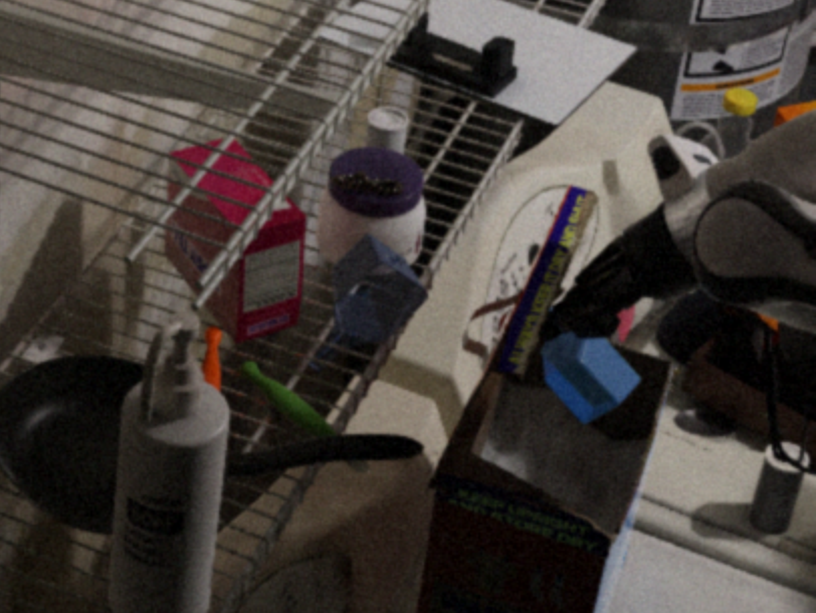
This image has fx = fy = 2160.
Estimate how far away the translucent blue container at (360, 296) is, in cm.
201.2
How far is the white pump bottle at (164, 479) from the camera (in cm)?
162.5
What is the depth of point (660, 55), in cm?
290.9
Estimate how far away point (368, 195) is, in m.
2.03
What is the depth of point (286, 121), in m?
2.63
